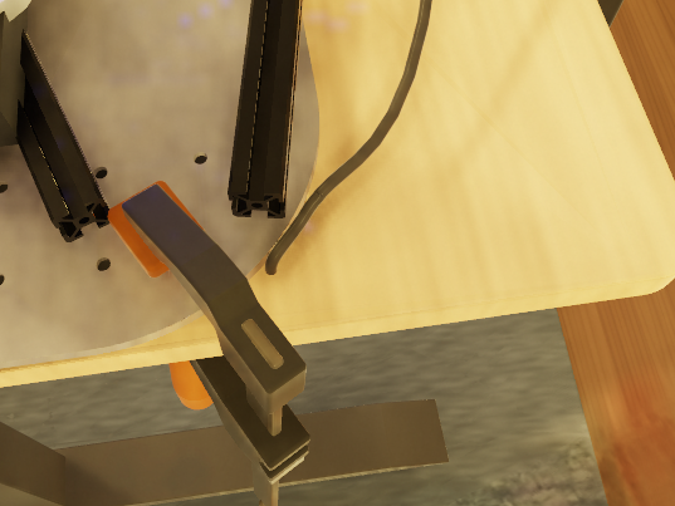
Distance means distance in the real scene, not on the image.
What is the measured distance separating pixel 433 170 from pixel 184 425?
0.792m

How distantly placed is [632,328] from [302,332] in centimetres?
91.3

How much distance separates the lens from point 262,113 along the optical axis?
0.289 m

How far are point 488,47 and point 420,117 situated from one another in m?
0.047

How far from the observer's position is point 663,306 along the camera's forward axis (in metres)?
1.103

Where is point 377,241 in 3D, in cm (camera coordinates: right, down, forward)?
(1.5, -0.4, 29.0)

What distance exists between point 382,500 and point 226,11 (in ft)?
2.568

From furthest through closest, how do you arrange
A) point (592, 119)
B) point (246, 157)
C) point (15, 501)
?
point (15, 501) → point (592, 119) → point (246, 157)

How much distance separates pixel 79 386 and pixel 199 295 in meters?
0.854

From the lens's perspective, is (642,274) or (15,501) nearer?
(642,274)

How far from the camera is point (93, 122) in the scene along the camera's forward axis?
30.3cm

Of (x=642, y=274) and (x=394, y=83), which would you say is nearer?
(x=642, y=274)

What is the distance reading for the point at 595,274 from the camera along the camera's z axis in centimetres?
28.6

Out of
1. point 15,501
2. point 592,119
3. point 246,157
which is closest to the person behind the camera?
point 246,157

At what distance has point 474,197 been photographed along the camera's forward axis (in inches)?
11.73

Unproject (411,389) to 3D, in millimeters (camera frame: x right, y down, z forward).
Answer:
(96, 181, 1039)

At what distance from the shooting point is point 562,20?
1.094ft

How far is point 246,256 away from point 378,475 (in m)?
0.772

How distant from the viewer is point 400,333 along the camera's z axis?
1070 mm

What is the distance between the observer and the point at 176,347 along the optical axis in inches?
10.73

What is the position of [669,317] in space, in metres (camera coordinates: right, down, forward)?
(0.452, 0.086, 1.097)

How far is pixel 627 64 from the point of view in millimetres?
1268
